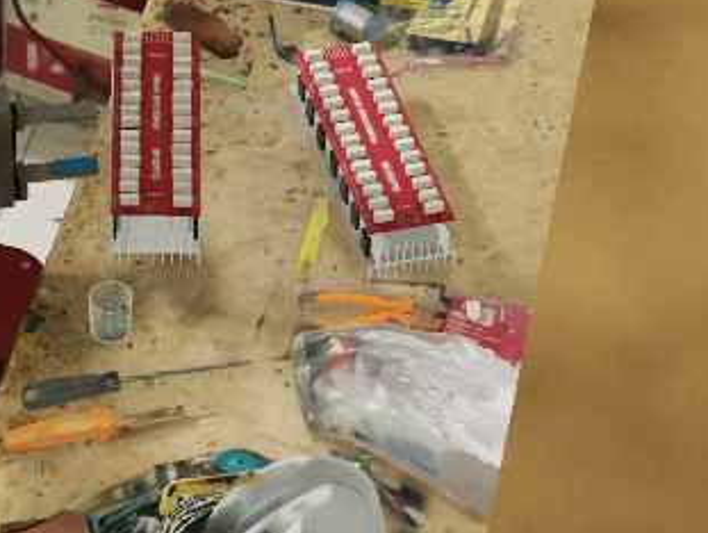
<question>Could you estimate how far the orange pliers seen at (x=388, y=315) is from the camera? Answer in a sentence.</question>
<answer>The range from the camera to the orange pliers seen at (x=388, y=315) is 9.2 feet.</answer>
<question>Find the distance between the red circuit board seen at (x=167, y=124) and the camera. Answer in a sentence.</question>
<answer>From the viewpoint of this photo, the red circuit board seen at (x=167, y=124) is 9.6 feet away.</answer>
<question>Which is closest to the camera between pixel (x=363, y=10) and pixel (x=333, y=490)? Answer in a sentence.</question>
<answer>Depth-wise, of pixel (x=363, y=10) and pixel (x=333, y=490), the nearer is pixel (x=333, y=490).</answer>
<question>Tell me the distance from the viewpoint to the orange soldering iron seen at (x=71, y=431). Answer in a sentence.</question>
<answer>In this image, the depth of the orange soldering iron seen at (x=71, y=431) is roughly 8.7 feet.</answer>
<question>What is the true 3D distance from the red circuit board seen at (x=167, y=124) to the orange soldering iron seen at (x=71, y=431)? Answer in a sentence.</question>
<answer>The distance from the red circuit board seen at (x=167, y=124) to the orange soldering iron seen at (x=71, y=431) is 1.4 feet.</answer>
